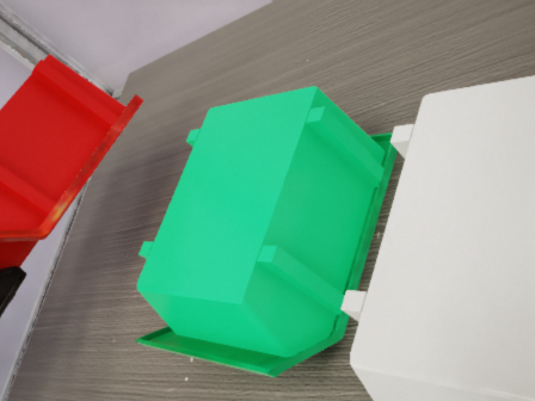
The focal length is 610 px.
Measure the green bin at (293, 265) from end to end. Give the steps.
Real size ≈ 17.2 cm
Opposite edges: (221, 365), (301, 88)
Size in the image = √((301 - 221)² + (365 - 88)²) = 288 px
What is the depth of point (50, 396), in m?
0.537
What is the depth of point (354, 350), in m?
0.259
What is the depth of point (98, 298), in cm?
56.0
